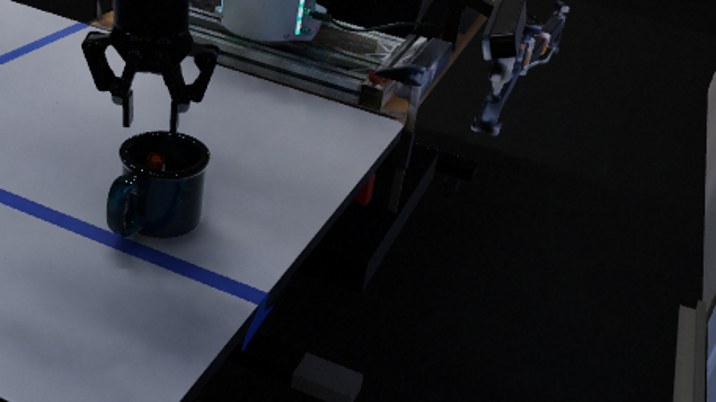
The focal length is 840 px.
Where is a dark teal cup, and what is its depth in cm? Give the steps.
Location: (165, 209)
Edges: (150, 237), (165, 130)
Size in pixels = sqrt((165 - 150)**2 + (237 - 130)**2) = 108 px
True size ~ 13.1 cm
Distance from the camera = focal length * true size / size in pixels = 840 * 13.1 / 108 = 101.9 cm
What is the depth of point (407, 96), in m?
1.407
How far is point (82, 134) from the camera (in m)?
1.174
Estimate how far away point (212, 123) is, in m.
1.256
